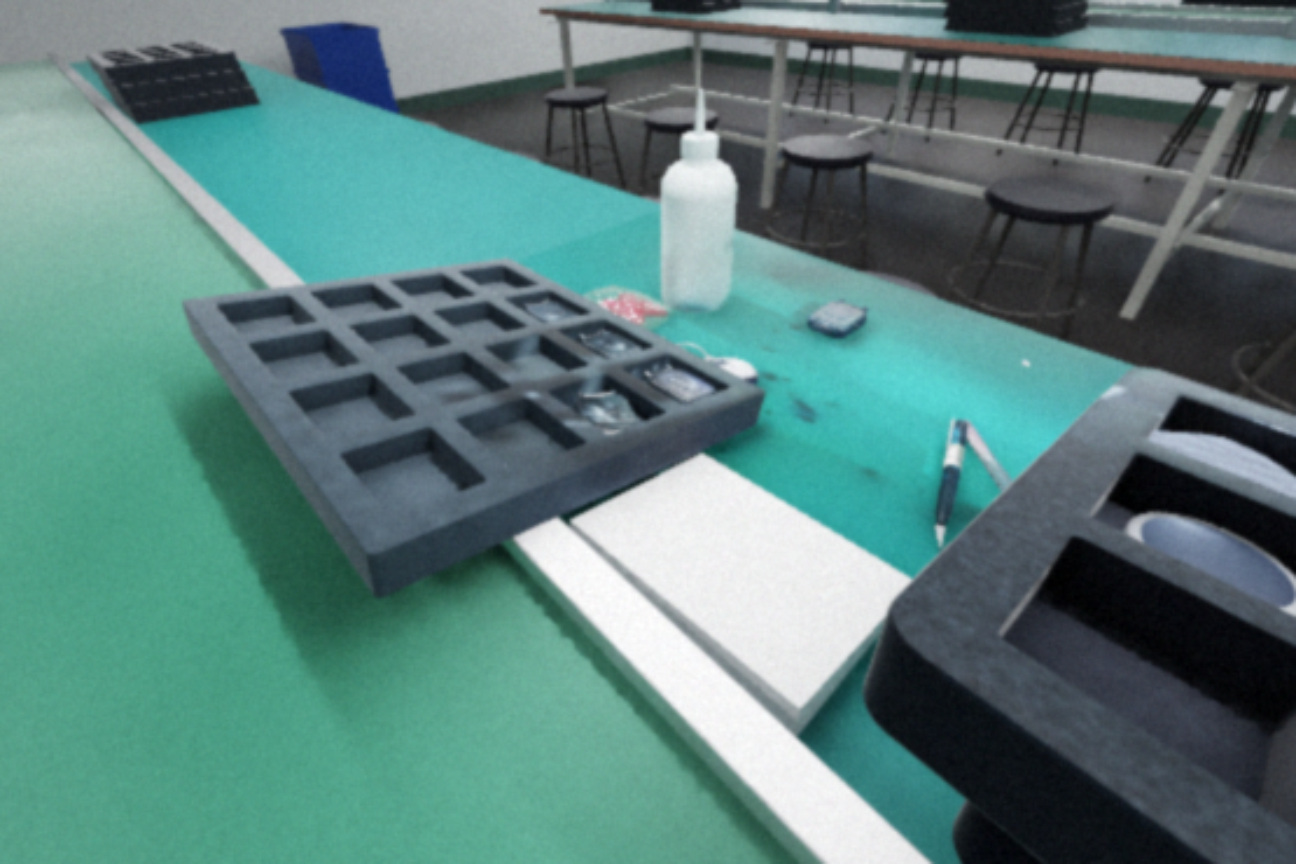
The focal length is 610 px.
**Is the white plastic bottle at column 706, row 239 nearer to the camera than the black tray at column 456, row 449, or the other way round? Tell me briefly.**
the black tray

**How wide does the white plastic bottle at column 706, row 239 measure? Tell me briefly.**
I'd say 6.8cm.

**real length of the white plastic bottle at column 706, row 239? Tell me briefly.**
Looks like 14.0cm.

